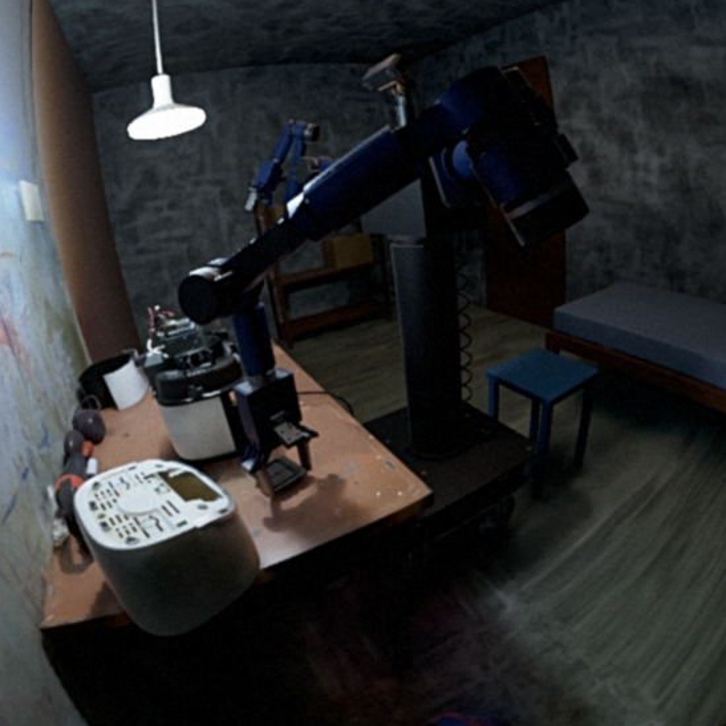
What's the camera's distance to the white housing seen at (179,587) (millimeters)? 382
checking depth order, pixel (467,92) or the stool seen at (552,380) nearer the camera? pixel (467,92)
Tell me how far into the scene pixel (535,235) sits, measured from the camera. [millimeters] 318
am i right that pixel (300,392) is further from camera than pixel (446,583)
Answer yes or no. No
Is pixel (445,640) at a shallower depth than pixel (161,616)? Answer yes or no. No
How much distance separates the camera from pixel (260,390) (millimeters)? 550
